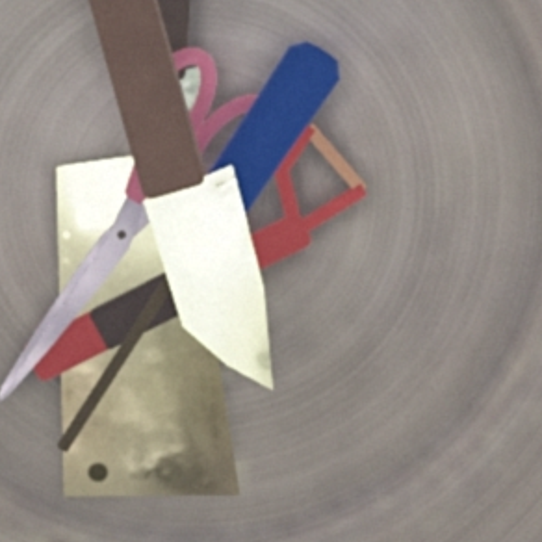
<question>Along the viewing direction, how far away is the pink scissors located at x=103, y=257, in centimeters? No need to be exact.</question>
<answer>50</answer>
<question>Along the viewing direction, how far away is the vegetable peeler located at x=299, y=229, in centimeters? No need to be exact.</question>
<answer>50</answer>
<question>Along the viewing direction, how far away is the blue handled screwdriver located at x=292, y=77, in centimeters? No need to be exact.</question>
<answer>47</answer>
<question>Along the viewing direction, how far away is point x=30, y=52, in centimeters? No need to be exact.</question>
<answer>50</answer>
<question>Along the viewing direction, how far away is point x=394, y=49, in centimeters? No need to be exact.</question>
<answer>50</answer>
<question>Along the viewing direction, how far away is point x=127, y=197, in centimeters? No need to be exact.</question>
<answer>49</answer>
